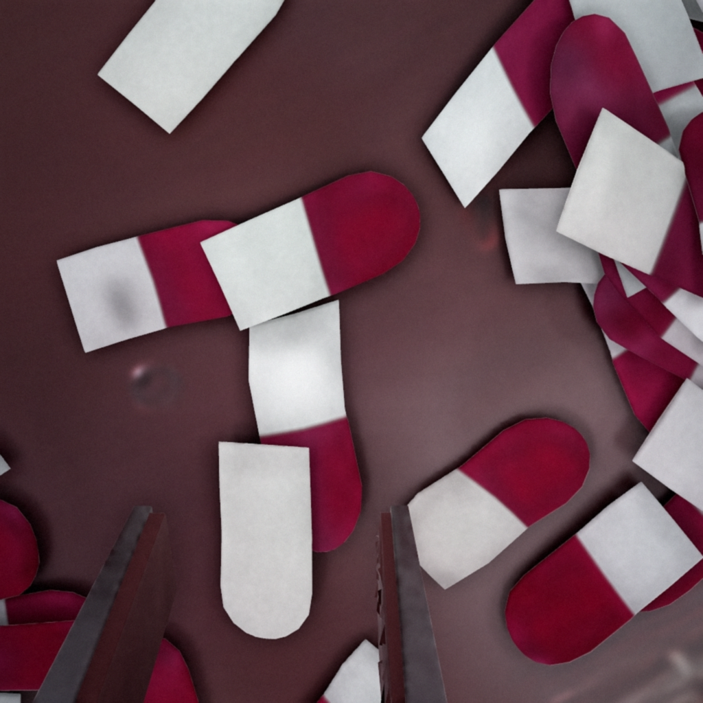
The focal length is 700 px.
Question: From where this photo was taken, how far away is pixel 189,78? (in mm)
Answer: Around 163 mm

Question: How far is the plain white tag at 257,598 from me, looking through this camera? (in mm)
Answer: Around 175 mm

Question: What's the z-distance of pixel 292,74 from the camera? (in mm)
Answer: Around 167 mm

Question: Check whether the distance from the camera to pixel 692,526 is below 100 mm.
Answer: No

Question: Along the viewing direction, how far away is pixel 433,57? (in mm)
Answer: Around 166 mm

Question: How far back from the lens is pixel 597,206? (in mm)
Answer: Around 148 mm

